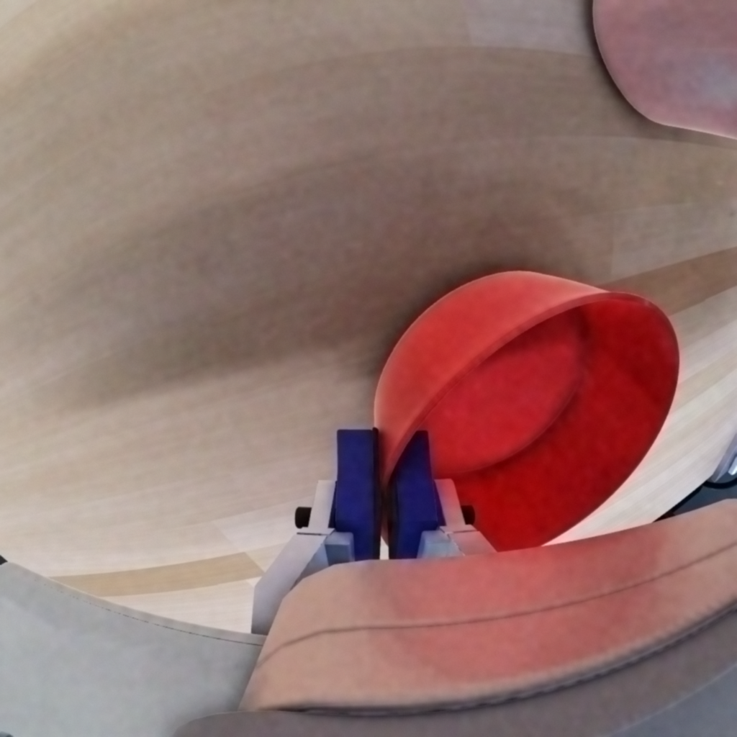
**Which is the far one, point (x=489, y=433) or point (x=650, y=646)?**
Point (x=489, y=433)

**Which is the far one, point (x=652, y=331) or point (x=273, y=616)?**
Point (x=652, y=331)

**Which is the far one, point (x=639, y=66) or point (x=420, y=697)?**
Point (x=639, y=66)

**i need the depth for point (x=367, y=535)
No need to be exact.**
8 cm

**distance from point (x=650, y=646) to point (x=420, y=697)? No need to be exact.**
2 cm

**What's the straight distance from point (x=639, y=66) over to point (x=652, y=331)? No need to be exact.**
10 cm

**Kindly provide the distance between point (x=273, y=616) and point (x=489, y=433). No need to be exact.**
12 cm

